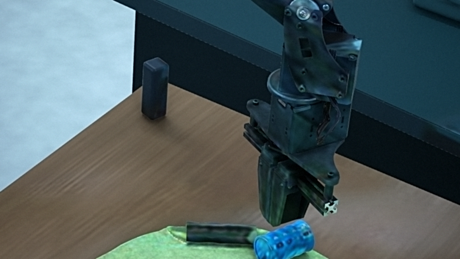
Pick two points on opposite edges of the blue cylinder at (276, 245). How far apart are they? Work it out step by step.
Actual size ≈ 4.1 cm
Endpoints: (255, 254), (312, 232)
Size in pixels = sqrt((312 - 255)^2 + (254 - 232)^2) = 61 px
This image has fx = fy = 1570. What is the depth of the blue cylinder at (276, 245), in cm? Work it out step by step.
Distance from the camera = focal length * actual size / size in pixels = 1570 * 4.1 / 61 = 105.5 cm
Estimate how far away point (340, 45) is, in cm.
97.1
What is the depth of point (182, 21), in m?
1.32
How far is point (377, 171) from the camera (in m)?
1.16
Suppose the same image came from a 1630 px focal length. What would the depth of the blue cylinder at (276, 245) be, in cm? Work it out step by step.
Distance from the camera = focal length * actual size / size in pixels = 1630 * 4.1 / 61 = 109.6 cm
